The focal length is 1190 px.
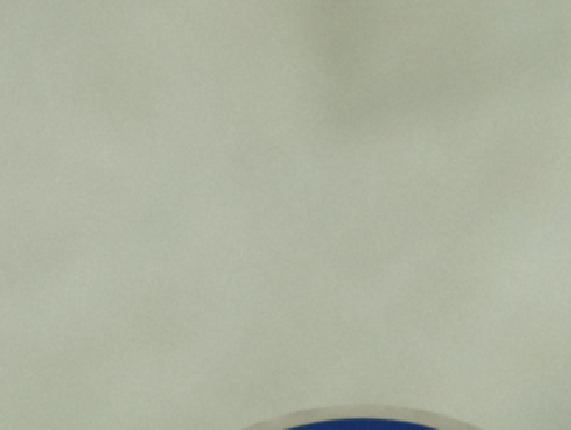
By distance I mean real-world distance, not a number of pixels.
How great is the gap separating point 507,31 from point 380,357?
0.109 meters

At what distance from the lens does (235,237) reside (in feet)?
1.086

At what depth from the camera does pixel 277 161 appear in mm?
327

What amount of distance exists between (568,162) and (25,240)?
0.174 meters

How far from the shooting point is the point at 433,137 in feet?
1.142

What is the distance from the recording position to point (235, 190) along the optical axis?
0.325m

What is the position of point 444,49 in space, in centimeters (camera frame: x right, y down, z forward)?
(4.5, -4.7, 33.7)

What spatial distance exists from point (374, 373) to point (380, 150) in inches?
3.01

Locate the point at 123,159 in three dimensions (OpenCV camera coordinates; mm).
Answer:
(-41, -14, 306)

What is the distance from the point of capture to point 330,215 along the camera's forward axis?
1.124 ft

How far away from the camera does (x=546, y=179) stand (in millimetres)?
376

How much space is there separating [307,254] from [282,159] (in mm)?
33

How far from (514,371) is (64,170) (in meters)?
0.182

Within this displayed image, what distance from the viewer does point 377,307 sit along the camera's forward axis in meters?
0.365

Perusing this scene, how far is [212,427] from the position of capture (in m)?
0.355

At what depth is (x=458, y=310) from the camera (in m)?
0.382

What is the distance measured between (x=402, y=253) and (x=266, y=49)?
0.278 feet

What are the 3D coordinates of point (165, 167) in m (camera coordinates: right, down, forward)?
(-0.031, -0.012, 0.312)
